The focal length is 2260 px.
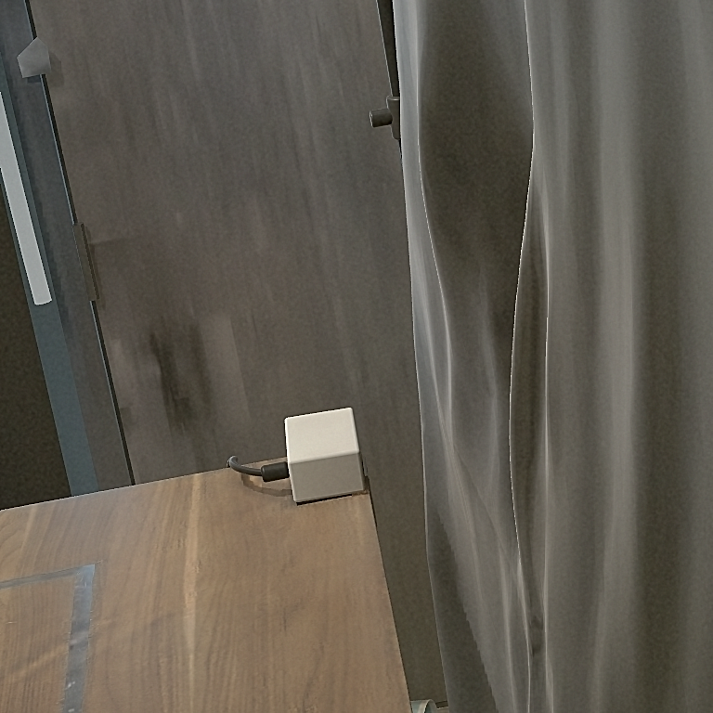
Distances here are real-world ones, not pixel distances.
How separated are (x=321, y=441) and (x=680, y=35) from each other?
115.8 cm

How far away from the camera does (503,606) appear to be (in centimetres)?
185.7

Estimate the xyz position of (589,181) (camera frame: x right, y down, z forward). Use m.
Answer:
(0.140, -0.105, 1.360)

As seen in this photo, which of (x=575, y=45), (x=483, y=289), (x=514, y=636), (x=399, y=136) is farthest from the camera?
(x=399, y=136)

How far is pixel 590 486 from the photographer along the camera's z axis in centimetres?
140.5

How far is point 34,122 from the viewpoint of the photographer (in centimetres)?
338.7

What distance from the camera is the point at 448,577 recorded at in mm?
2284

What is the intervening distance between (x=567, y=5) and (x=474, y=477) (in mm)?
664

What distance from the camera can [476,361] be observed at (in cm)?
191.2

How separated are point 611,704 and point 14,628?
0.820 meters

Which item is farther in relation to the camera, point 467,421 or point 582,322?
point 467,421

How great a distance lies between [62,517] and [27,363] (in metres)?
1.197

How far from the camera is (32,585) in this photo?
2103 mm

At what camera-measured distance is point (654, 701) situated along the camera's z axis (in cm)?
123.1

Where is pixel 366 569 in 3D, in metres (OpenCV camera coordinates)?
(0.009, 0.188, 1.993)

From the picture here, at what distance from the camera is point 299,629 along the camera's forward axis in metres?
1.891

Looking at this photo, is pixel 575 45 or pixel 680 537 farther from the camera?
pixel 575 45
